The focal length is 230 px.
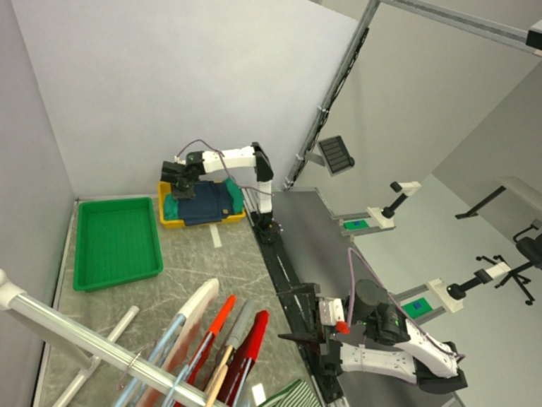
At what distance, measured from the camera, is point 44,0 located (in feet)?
1.927

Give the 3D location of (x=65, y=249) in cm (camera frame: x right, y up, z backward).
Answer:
(-74.3, -16.8, -84.1)

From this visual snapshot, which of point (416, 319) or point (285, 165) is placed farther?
point (285, 165)

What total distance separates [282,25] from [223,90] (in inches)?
12.12

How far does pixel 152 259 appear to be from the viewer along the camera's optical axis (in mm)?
897

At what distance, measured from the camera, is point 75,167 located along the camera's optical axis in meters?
0.921

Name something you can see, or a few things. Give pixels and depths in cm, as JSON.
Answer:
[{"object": "wooden hanger", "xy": [217, 382], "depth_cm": 25.8}, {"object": "green tray", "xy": [102, 241], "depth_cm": 88.8}, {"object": "light blue hanger", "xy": [186, 367], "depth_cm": 27.0}, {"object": "clothes rack", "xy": [56, 323], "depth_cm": 26.2}, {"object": "teal cloth", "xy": [239, 200], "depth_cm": 115.6}, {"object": "keyboard", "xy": [332, 149], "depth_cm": 122.0}]

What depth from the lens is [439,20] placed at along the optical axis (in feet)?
2.178

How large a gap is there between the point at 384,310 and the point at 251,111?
886 mm

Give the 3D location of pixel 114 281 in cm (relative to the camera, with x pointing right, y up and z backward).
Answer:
(-50.5, -25.2, -74.9)

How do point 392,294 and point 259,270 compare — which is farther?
point 392,294

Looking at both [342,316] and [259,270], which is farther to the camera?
[259,270]

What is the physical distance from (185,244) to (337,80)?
976 millimetres

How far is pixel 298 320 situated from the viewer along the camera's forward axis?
35.59 inches

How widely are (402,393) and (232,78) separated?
51.89 inches

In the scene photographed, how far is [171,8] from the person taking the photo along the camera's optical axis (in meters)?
0.683

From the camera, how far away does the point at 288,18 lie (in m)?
0.811

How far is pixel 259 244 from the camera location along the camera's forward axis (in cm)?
109.7
